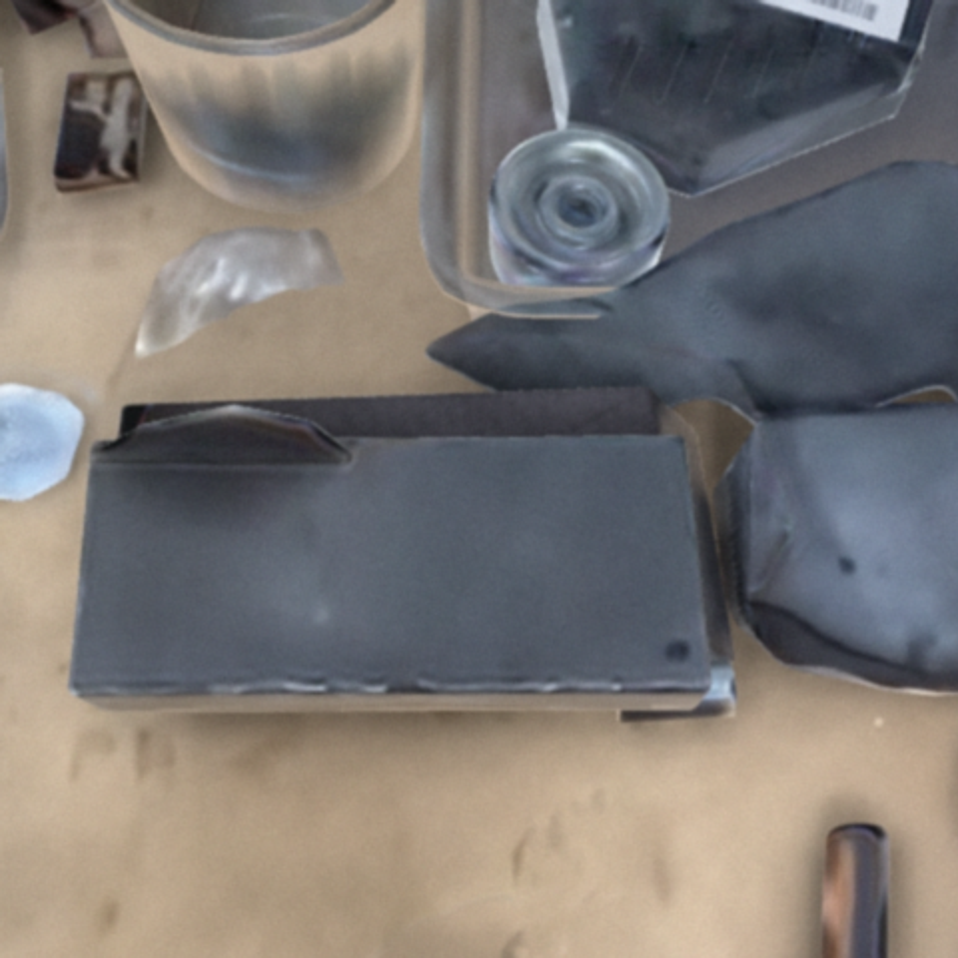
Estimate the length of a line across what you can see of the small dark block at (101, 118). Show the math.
Real size ≈ 3.5 cm
Endpoints: (95, 193), (105, 70)
Size in pixels = sqrt((105 - 95)^2 + (193 - 70)^2) = 123 px
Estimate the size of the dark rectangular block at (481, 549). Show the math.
Real size ≈ 13.1 cm
Endpoints: (82, 551), (716, 548)
Size in pixels = sqrt((716 - 82)^2 + (551 - 548)^2) = 634 px
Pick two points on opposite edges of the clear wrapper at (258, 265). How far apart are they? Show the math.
Real size ≈ 4.8 cm
Endpoints: (146, 307), (329, 239)
Size in pixels = sqrt((329 - 146)^2 + (307 - 239)^2) = 195 px
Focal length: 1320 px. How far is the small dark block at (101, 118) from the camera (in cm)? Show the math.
Distance = focal length * real size / size in pixels = 1320 * 3.5 / 123 = 37.6 cm
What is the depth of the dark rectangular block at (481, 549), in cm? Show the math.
Distance = focal length * real size / size in pixels = 1320 * 13.1 / 634 = 27.3 cm
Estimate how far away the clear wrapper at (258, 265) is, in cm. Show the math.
Distance = focal length * real size / size in pixels = 1320 * 4.8 / 195 = 32.5 cm
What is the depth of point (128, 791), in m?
0.300
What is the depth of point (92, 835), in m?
0.295
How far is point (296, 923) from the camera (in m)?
0.294
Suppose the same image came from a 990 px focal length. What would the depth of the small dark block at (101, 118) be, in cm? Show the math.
Distance = focal length * real size / size in pixels = 990 * 3.5 / 123 = 28.2 cm
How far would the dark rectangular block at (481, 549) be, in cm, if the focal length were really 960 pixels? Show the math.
Distance = focal length * real size / size in pixels = 960 * 13.1 / 634 = 19.8 cm
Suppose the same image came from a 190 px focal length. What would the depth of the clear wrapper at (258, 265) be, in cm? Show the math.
Distance = focal length * real size / size in pixels = 190 * 4.8 / 195 = 4.7 cm
